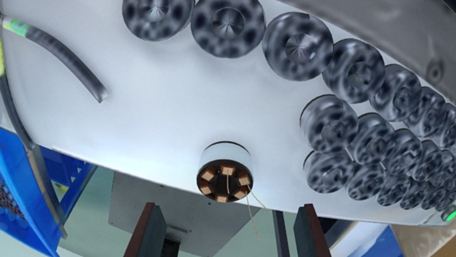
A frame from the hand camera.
How big is the sideways gap from the hand to the wound stator located at <224, 154>, and which way?
Answer: Left 0.003 m.
How big is the sideways gap from the hand to the spot at <344, 158>, and which way?
[a] right 0.073 m
[b] left 0.073 m
Answer: a
How big is the sideways gap from the hand to the spot at <326, 114>, and which way?
[a] left 0.054 m
[b] right 0.054 m
Answer: b
How big is the sideways gap from the hand to the spot at <242, 190>, and which way?
Answer: Right 0.007 m.
would 0.028 m of forward travel leave the gripper short of the spot at <242, 190>
[a] Yes
[b] No
Answer: b
How far forward is the wound stator located at <224, 154>, measured from the fingertips along where the gripper points?
Answer: 0.024 m.
